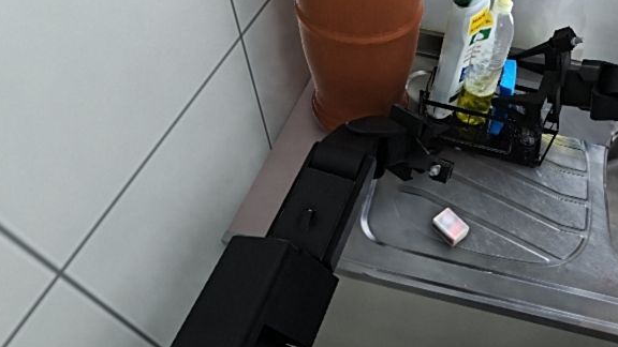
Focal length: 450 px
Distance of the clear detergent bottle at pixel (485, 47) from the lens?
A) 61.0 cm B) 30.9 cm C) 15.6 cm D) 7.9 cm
A

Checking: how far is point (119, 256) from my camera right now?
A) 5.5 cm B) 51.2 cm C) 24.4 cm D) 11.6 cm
B

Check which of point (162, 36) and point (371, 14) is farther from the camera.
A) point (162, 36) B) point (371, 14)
B

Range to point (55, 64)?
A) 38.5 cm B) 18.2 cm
A

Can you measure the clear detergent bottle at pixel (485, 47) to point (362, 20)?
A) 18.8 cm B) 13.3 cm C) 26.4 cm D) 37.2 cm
A

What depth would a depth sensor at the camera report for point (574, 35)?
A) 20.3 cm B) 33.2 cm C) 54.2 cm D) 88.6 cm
C

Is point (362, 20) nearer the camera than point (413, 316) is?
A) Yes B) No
A

